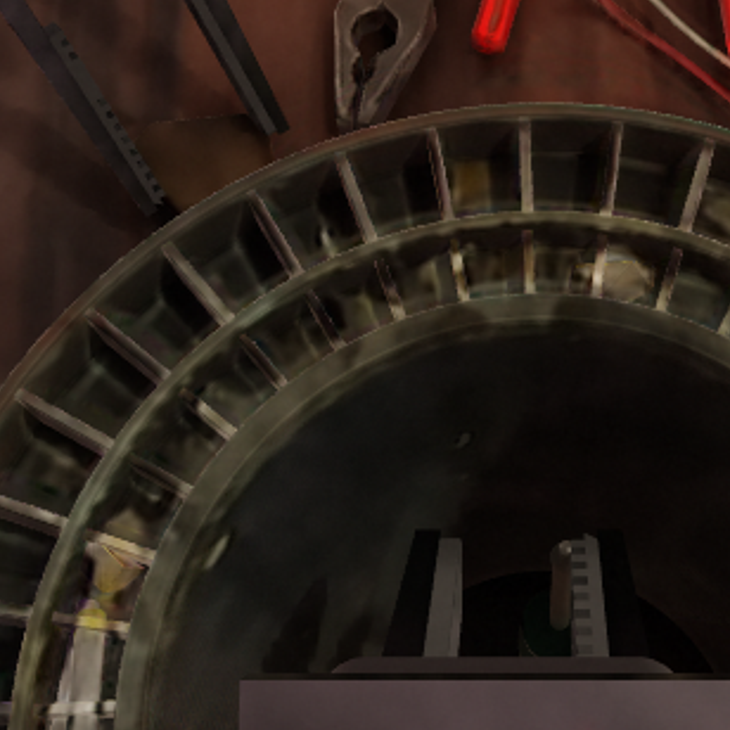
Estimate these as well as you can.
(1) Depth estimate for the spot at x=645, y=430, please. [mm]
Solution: 208mm.
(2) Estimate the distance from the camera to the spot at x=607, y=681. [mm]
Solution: 71mm.
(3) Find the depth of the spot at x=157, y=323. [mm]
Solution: 191mm.
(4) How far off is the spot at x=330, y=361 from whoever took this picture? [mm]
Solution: 176mm.
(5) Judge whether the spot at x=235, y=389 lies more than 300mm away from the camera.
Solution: No.
